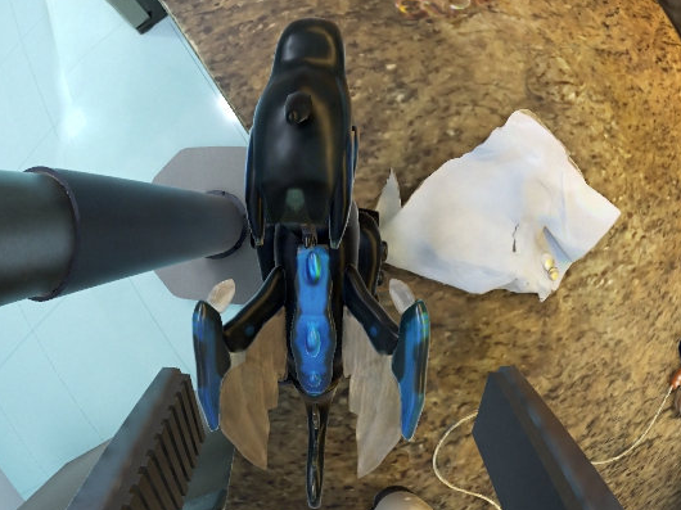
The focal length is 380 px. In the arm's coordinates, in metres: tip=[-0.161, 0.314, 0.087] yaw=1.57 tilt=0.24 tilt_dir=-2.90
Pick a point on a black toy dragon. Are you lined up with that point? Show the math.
Black toy dragon: at (306, 276)
Where the gripper would land: (344, 297)
Error right in the picture ≈ -0.020 m
Error up in the picture ≈ 0.012 m
Picture right, in the arm's axes = (cos(yaw), sin(yaw)) = (cos(1.57), sin(1.57)) = (0.001, 1.000)
Picture up, in the arm's axes = (-sin(yaw), cos(yaw)) = (-1.000, 0.001)
Move = error right × picture right + error up × picture up = -0.020 × (0.001, 1.000) + 0.012 × (-1.000, 0.001) = (-0.012, -0.020) m
Target = tip + move = (-0.161, 0.314) + (-0.012, -0.020) = (-0.173, 0.294) m
Length of the move = √((-0.012)² + (-0.020)²) = 0.023 m
Lined up (within 0.02 m)? 0.023 ≥ 0.02, so no
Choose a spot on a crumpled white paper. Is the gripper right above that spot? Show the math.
Crumpled white paper: at (454, 208)
Where the gripper would land: (344, 297)
Error right in the picture ≈ 0.086 m
Error up in the picture ≈ 0.054 m
Picture right, in the arm's axes = (cos(yaw), sin(yaw)) = (cos(1.57), sin(1.57)) = (0.001, 1.000)
Picture up, in the arm's axes = (-sin(yaw), cos(yaw)) = (-1.000, 0.001)
Move = error right × picture right + error up × picture up = 0.086 × (0.001, 1.000) + 0.054 × (-1.000, 0.001) = (-0.054, 0.086) m
Target = tip + move = (-0.161, 0.314) + (-0.054, 0.086) = (-0.215, 0.400) m
Length of the move = √((-0.054)² + 0.086²) = 0.102 m
Lined up (within 0.02 m)? 0.102 ≥ 0.02, so no
